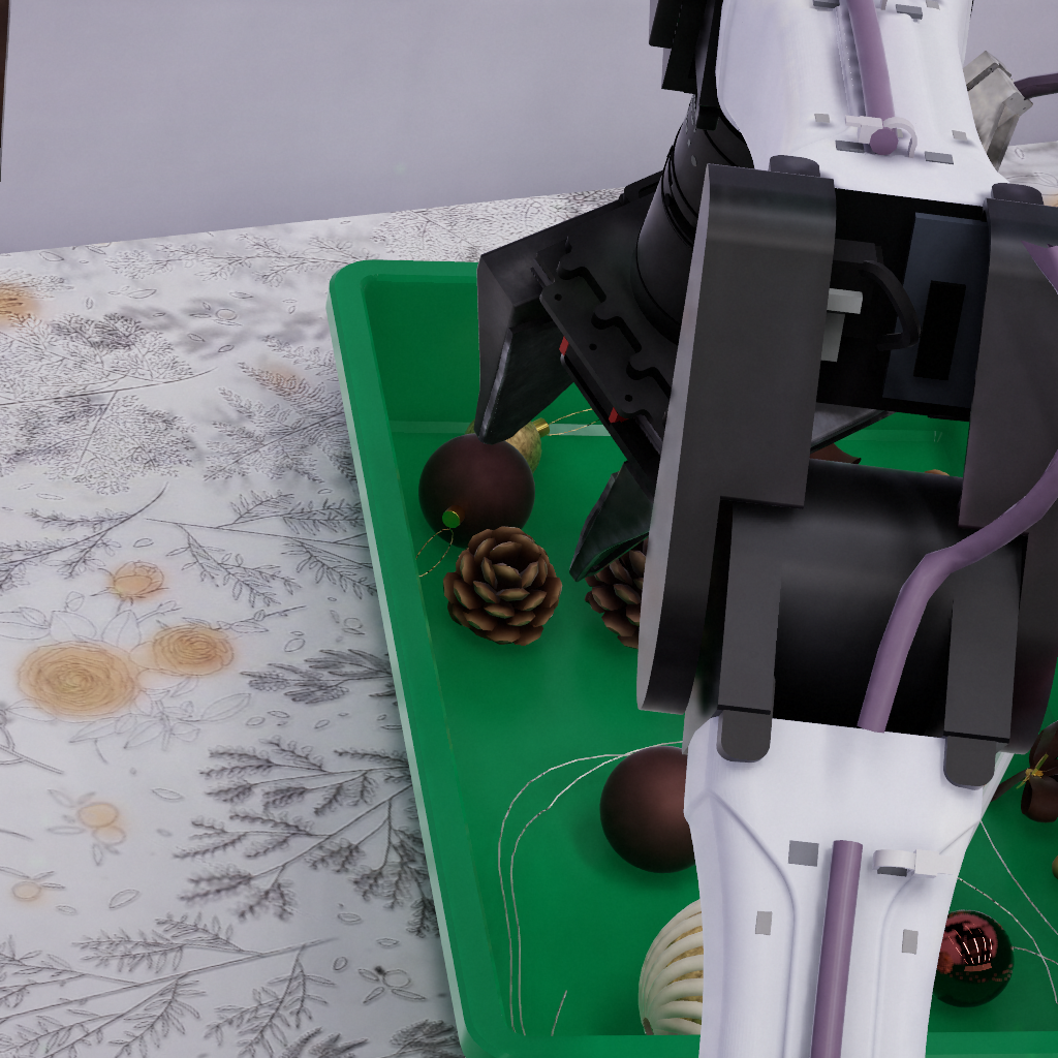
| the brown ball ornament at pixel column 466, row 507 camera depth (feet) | 4.7 |
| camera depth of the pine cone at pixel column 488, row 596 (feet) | 4.6 |
